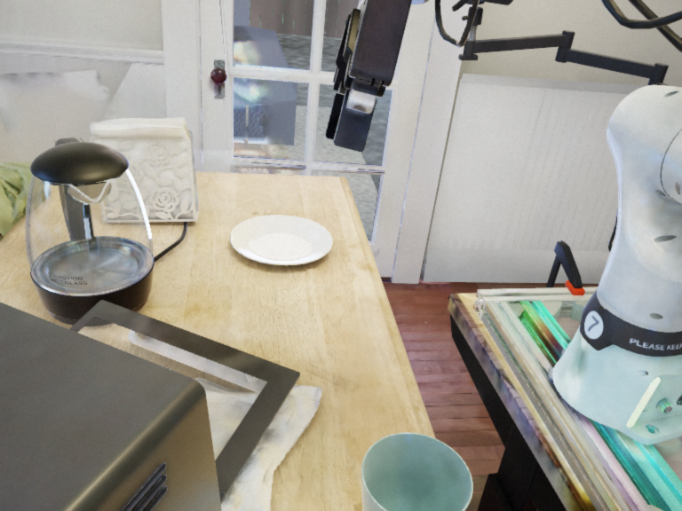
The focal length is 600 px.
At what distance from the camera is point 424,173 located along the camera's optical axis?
239.7 cm

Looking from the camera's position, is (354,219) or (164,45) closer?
(354,219)

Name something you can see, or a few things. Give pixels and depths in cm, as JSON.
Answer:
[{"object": "electric kettle", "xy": [80, 226], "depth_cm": 71.8}, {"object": "white plate", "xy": [273, 245], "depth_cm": 101.9}, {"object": "white napkin holder", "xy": [181, 163], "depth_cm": 99.3}]

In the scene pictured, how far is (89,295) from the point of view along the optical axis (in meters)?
0.759

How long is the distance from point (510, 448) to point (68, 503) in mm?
681

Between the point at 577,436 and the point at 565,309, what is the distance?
333 millimetres

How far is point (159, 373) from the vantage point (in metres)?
0.437

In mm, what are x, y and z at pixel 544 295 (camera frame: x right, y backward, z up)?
(344, -1015, -68)

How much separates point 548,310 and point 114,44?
172.8cm

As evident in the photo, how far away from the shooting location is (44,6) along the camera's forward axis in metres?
1.954

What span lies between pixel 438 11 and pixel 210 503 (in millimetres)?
513

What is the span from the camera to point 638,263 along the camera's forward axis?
0.671 m

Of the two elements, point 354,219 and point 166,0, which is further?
point 166,0

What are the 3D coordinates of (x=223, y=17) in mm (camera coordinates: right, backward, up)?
(-398, -2033, 806)

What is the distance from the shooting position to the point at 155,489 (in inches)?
16.03

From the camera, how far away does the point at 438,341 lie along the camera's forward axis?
2.324 meters

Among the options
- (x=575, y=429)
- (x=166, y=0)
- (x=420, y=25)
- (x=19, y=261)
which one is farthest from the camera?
(x=420, y=25)

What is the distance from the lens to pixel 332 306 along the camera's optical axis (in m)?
0.887
